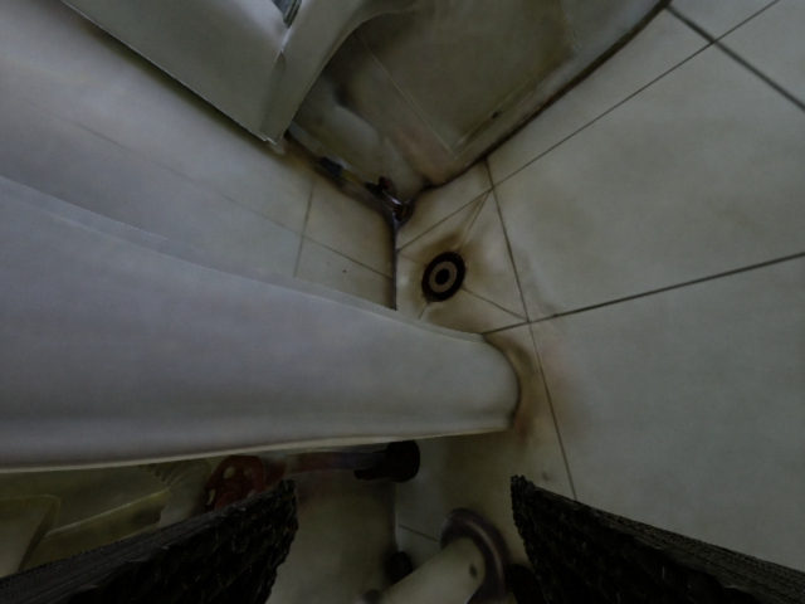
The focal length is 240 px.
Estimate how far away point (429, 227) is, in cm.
59.8
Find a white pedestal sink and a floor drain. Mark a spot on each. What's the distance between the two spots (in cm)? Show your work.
White pedestal sink: pixel (152, 324), depth ≈ 11.1 cm
Floor drain: pixel (433, 282), depth ≈ 54.5 cm
Difference across the image ≈ 19.5 cm
Depth difference = 54.5 - 11.1 = 43.4 cm
Distance = sqrt(difference across the image^2 + depth difference^2) = sqrt(19.5^2 + 43.4^2) = 47.6 cm
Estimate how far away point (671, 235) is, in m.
0.28
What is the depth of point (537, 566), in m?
0.07
